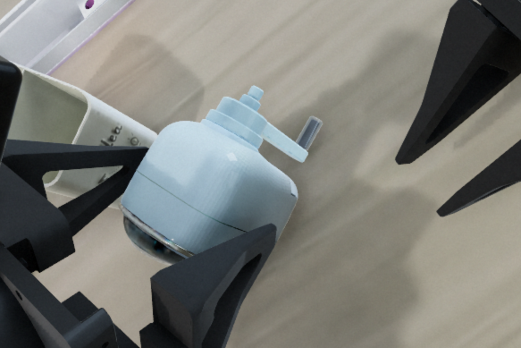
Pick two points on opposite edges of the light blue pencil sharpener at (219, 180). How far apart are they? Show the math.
Actual span ≈ 8.8 cm
Opposite edges: (151, 145), (290, 217)
Span in the image = √((290 − 151)² + (217 − 145)²) = 157 px
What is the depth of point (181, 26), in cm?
35.8
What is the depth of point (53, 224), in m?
0.164
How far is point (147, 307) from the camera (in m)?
0.293
